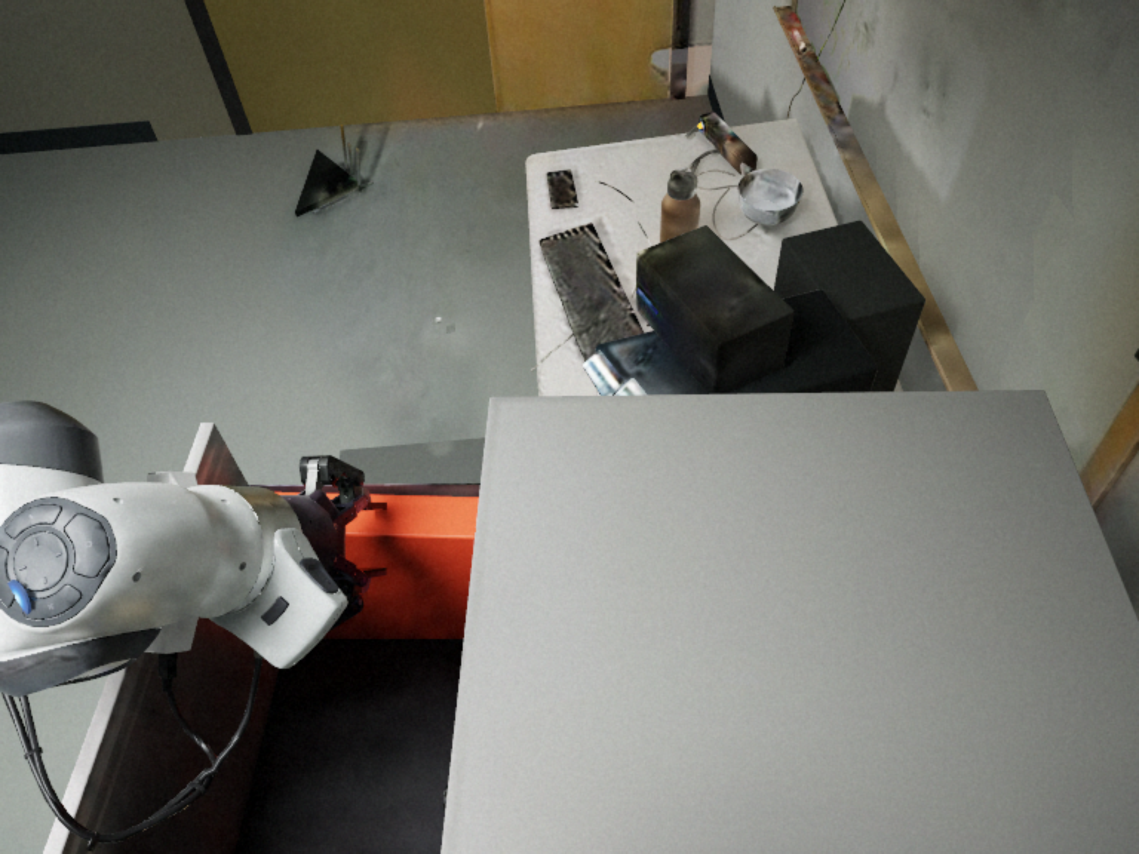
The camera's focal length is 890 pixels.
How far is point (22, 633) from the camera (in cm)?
49.7
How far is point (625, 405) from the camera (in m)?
0.758
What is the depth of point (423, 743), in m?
0.902
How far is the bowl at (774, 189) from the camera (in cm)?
214.2
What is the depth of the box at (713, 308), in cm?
136.4
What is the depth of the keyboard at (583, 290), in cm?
215.3
